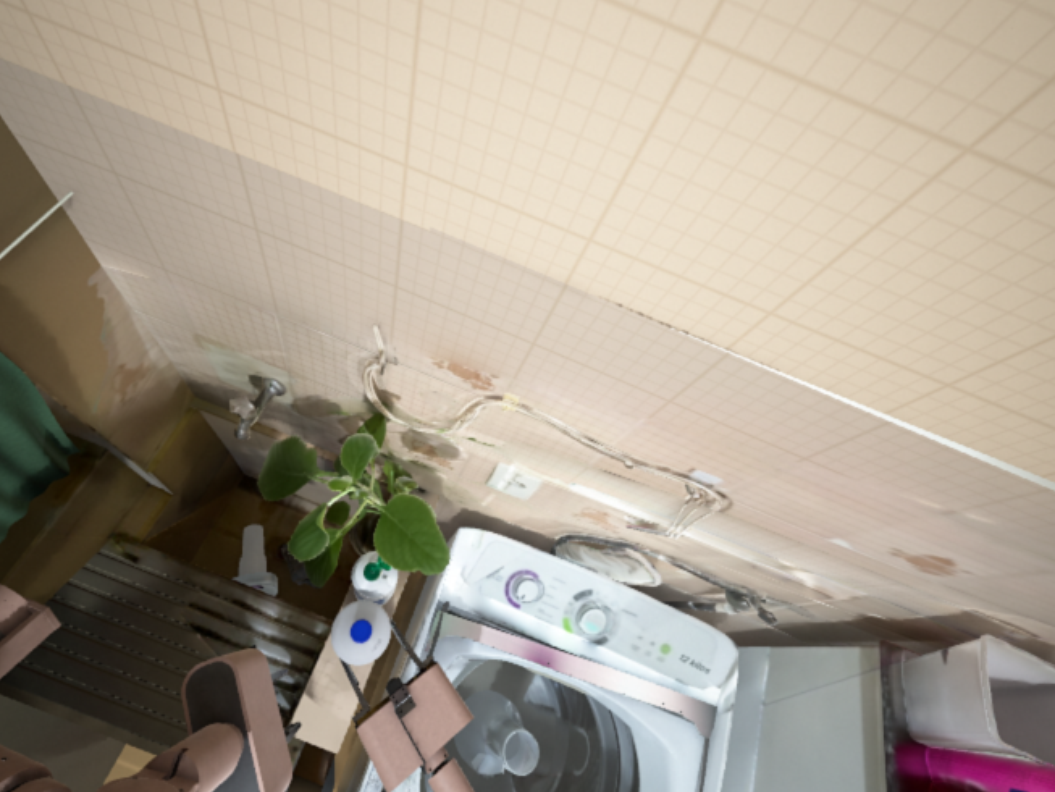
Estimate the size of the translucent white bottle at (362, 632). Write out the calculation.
True size ≈ 8.7 cm
Edges: (331, 632), (390, 632)
Apparent size = 390 − 331 = 59 px
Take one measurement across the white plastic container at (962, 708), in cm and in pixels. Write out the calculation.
True size ≈ 14.4 cm
Edges: (996, 756), (1018, 648)
Apparent size = √((1018 − 996)² + (756 − 648)²) = 110 px
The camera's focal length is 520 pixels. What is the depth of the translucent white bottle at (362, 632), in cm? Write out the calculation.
Distance from the camera = focal length × true size / apparent size = 520 × 8.7 / 59 = 76.7 cm
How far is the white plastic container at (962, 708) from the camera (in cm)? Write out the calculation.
Distance from the camera = focal length × true size / apparent size = 520 × 14.4 / 110 = 68.1 cm
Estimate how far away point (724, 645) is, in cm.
106.3
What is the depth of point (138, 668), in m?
0.914
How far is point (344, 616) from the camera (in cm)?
78.0
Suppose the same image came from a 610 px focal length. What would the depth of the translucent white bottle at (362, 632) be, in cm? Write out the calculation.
Distance from the camera = focal length × true size / apparent size = 610 × 8.7 / 59 = 89.9 cm
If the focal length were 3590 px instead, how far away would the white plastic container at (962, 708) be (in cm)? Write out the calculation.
Distance from the camera = focal length × true size / apparent size = 3590 × 14.4 / 110 = 470.0 cm
